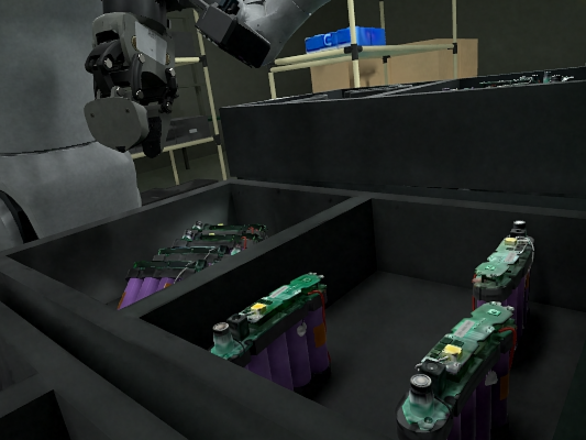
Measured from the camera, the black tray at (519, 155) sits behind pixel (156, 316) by 14.0 cm.
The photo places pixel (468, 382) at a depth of 22.6 cm.
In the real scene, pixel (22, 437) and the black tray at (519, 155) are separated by 48.6 cm, point to point.
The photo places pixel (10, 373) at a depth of 32.7 cm.
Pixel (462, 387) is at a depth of 22.1 cm.
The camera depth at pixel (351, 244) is 50.2 cm.
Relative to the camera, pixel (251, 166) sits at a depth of 72.3 cm.
